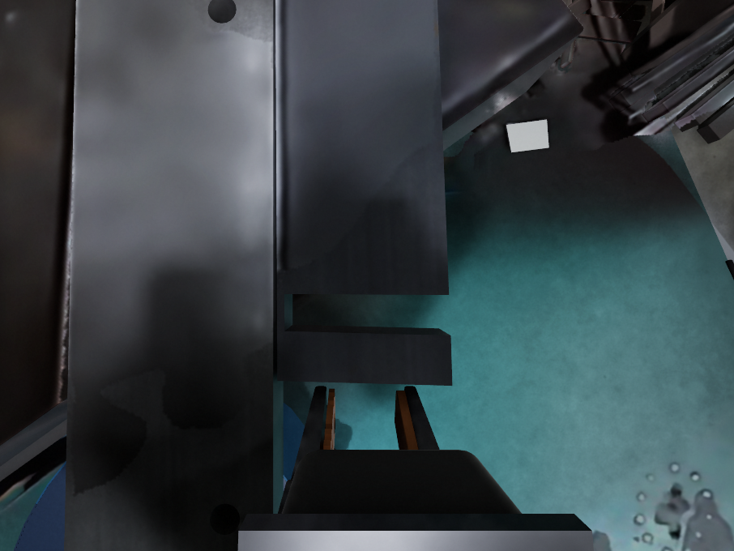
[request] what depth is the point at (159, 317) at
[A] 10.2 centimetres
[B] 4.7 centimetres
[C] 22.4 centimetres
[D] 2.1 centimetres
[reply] [A] 10.2 centimetres
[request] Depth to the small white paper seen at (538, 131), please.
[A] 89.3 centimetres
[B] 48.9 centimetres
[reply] [A] 89.3 centimetres
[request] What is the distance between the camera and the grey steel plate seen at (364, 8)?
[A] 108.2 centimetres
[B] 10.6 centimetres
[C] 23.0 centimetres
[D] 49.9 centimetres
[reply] [B] 10.6 centimetres
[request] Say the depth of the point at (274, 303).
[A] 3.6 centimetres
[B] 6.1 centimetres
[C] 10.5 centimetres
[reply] [C] 10.5 centimetres
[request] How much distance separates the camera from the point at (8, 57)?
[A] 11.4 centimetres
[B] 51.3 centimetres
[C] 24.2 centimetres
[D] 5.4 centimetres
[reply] [A] 11.4 centimetres
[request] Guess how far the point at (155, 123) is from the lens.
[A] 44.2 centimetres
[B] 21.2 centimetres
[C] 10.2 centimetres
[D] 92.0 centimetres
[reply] [C] 10.2 centimetres
